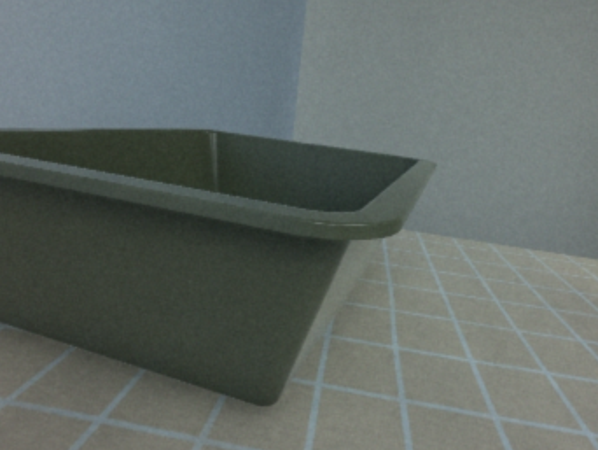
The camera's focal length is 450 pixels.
Along the camera's viewing axis, point 235,203 is 0.140m out.
In the comparison between point 560,365 and the grey-green box at 114,246, the closer to the camera is the grey-green box at 114,246.
Along the depth axis, point 229,69 lies beyond point 259,223 by 0.957m.
Relative to the camera, point 132,314 sits at a depth of 0.191m.
